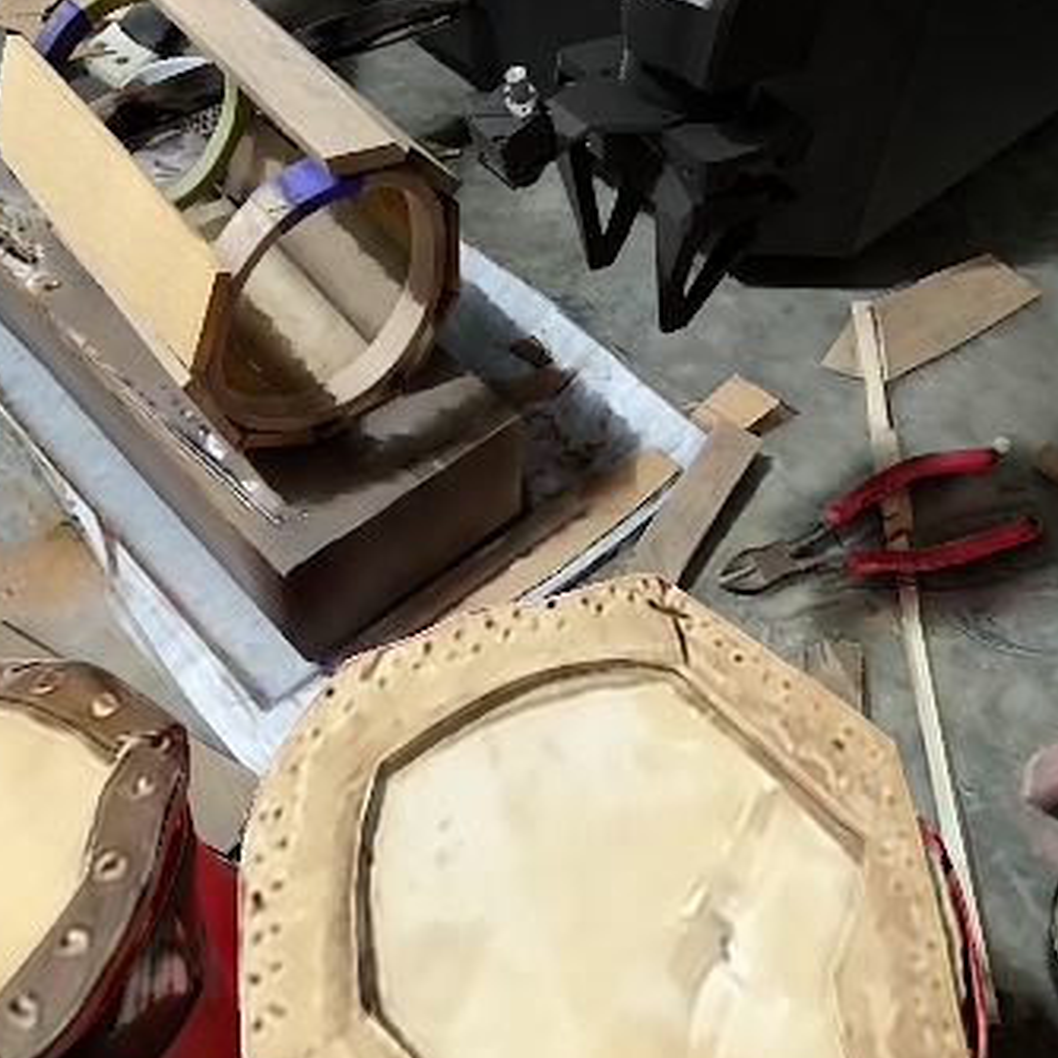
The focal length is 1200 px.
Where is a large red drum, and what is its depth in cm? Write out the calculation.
Pixel: (717, 1040)
Edge pixels: (238, 970), (975, 950)
Size in pixels = sqrt((975 - 238)^2 + (970 - 950)^2) = 737 px
True size ≈ 22.8 cm
Depth = focal length * true size / size in pixels = 1200 * 22.8 / 737 = 37.1 cm
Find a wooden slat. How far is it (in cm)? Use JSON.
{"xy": [669, 533], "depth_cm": 76.3}
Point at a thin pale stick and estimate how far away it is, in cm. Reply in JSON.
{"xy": [926, 707], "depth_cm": 71.1}
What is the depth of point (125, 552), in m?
0.784
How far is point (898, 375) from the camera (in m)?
0.831
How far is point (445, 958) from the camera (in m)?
0.368
